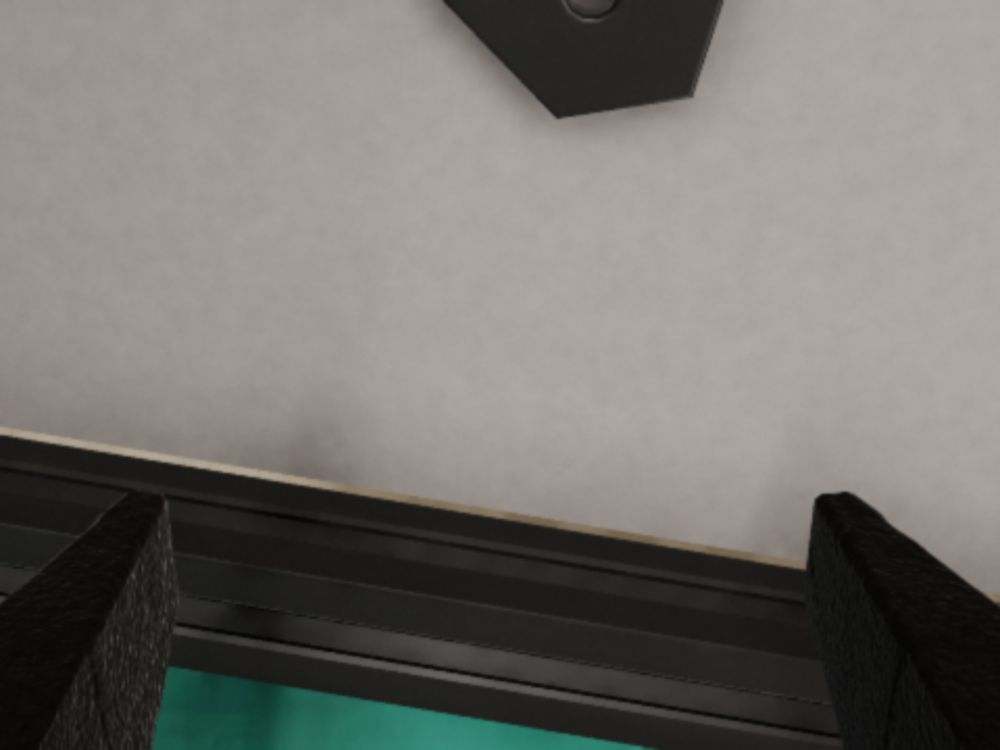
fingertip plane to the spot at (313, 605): 5 centimetres
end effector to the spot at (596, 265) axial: 7 centimetres
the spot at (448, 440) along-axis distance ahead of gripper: 7 centimetres
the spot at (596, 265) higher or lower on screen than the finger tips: higher
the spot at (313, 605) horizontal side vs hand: left
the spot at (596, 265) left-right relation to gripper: right
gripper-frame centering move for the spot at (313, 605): left by 2 centimetres; down by 4 centimetres
